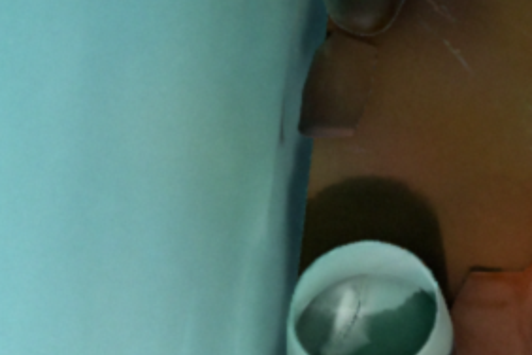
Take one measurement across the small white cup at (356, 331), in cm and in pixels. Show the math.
Actual size ≈ 6.1 cm
Opposite edges: (287, 331), (452, 331)
Apparent size = 452 - 287 = 165 px
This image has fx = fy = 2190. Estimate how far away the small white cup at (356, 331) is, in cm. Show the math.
Depth = focal length · actual size / apparent size = 2190 · 6.1 / 165 = 81.0 cm
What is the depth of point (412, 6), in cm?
88.2
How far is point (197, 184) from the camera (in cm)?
67.2
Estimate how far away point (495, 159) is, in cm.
84.9
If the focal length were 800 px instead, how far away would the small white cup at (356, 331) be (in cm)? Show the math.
Depth = focal length · actual size / apparent size = 800 · 6.1 / 165 = 29.6 cm
